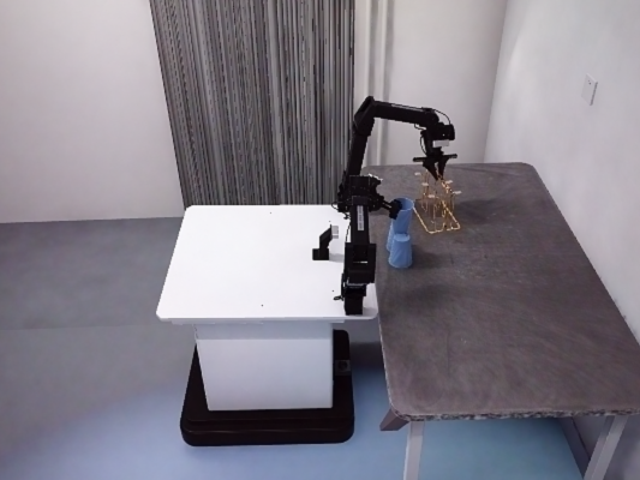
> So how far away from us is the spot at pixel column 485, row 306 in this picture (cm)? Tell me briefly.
It's about 209cm away.
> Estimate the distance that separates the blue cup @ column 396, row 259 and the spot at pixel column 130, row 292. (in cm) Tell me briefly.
169cm
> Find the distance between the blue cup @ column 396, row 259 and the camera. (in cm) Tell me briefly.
The depth is 225cm.
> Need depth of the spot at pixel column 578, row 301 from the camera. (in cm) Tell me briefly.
210cm.
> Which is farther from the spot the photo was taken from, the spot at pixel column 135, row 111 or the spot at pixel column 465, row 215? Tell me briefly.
The spot at pixel column 135, row 111 sits farther back.
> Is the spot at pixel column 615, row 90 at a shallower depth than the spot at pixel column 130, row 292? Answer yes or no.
Yes.
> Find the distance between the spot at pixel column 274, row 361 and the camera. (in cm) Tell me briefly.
Roughly 235cm from the viewpoint.
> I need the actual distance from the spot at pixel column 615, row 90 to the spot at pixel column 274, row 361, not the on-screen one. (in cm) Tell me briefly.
149cm or so.
